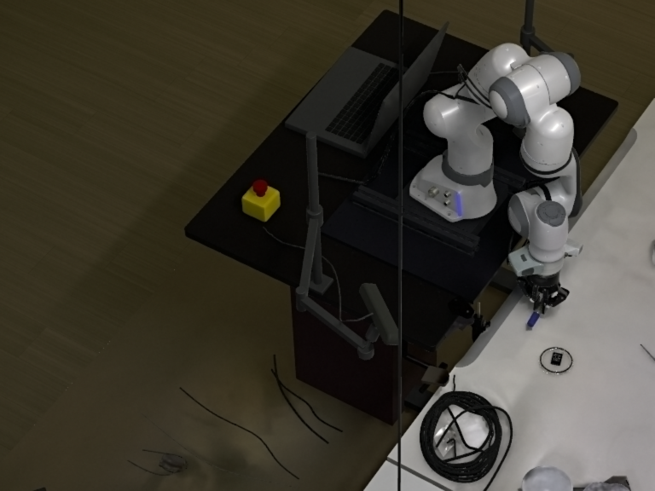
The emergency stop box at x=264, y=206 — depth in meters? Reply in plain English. The emergency stop box at x=264, y=206 sits 4.71 m from the camera.
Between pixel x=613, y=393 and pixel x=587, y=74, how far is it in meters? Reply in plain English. The 3D distance between pixel x=587, y=74 and pixel x=613, y=393 comes to 2.03 m.
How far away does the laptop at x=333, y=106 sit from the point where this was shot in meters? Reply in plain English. The image puts the laptop at x=333, y=106 at a depth of 5.00 m.
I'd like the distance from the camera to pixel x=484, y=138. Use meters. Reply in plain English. The distance from the camera to pixel x=484, y=138 comes out to 4.51 m.
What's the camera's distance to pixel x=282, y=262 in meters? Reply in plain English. In this image, the depth of pixel x=282, y=262 is roughly 4.66 m.
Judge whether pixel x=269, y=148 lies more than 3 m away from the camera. yes
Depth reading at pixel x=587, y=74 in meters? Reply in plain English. Seen from the camera, pixel x=587, y=74 lies at a depth of 6.24 m.
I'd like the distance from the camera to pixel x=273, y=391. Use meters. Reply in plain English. Pixel x=273, y=391 has a depth from the camera of 5.39 m.
